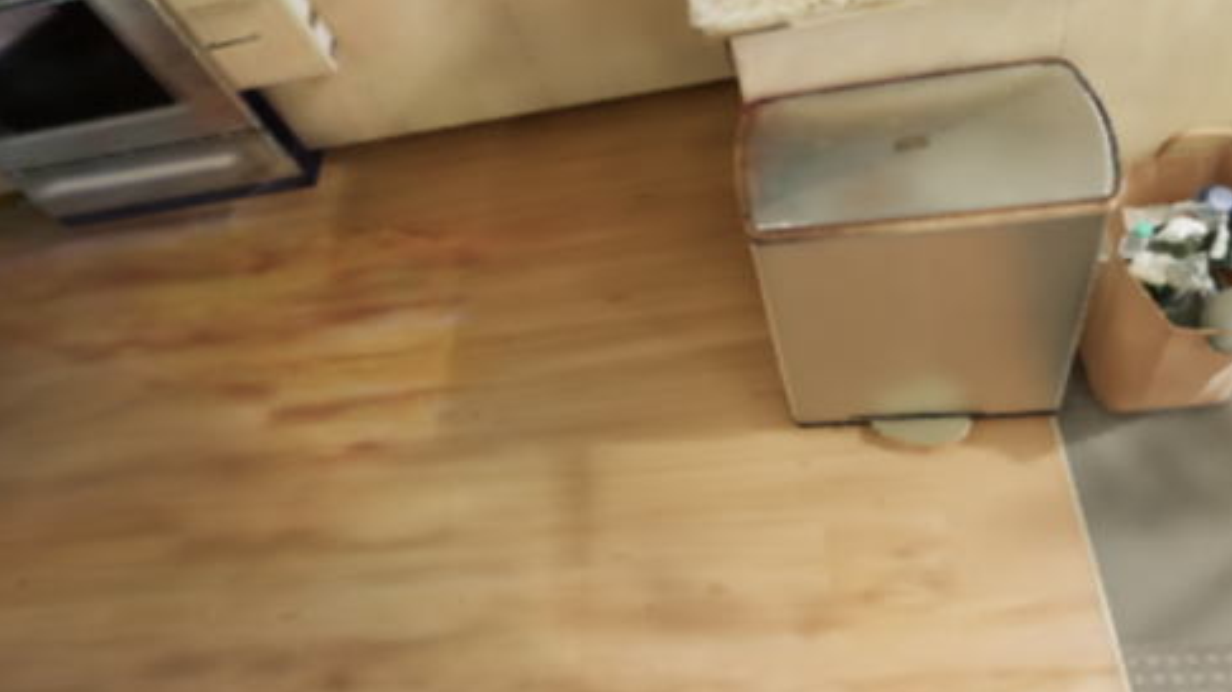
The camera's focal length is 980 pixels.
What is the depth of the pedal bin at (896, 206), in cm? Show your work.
Real size ≈ 46.0 cm
Edge pixels: (760, 285), (1104, 232)
Size in pixels = √((1104 - 760)² + (285 - 232)²) = 348 px
Distance from the camera = focal length · real size / size in pixels = 980 · 46.0 / 348 = 129.5 cm
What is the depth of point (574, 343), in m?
2.086
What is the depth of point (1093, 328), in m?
1.694
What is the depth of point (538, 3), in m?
2.087
